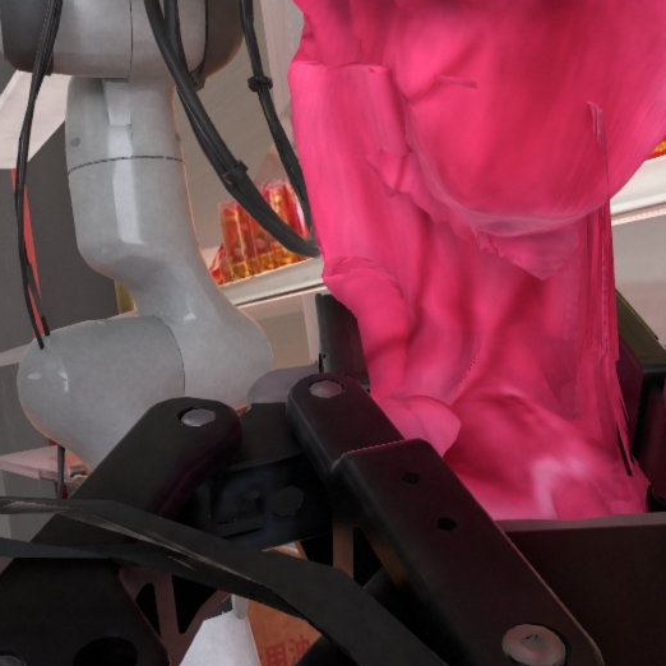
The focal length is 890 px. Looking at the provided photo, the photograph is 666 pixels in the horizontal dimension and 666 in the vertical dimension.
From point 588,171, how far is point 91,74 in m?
0.717

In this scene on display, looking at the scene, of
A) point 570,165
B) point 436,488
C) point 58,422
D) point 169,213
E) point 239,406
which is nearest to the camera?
point 436,488

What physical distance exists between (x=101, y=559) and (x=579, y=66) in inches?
3.43

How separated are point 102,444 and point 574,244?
693 mm

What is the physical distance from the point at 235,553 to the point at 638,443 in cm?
8.1

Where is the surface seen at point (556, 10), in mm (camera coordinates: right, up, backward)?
(30, 44, -121)

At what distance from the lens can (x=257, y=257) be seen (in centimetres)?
141.2

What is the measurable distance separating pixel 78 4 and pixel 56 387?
1.025 ft

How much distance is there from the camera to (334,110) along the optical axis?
14.4cm

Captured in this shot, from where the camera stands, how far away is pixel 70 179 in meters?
0.824

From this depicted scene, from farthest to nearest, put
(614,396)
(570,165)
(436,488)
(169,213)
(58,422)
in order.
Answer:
(169,213) → (58,422) → (614,396) → (570,165) → (436,488)

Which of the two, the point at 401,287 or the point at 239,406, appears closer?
the point at 401,287

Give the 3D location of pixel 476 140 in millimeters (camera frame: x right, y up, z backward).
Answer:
(19, 26, -121)

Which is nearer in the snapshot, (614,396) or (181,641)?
(181,641)

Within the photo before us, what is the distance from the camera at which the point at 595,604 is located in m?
0.092

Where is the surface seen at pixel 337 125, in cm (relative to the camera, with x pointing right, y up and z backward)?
(0.1, 3.4, -14.6)

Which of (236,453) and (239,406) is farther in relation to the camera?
(239,406)

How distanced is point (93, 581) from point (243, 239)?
4.543 feet

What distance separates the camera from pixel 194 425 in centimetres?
12.0

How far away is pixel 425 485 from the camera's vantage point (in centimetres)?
9.9

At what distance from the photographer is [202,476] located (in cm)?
11.5

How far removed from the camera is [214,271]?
1.759 m

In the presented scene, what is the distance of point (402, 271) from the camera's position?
0.529 feet
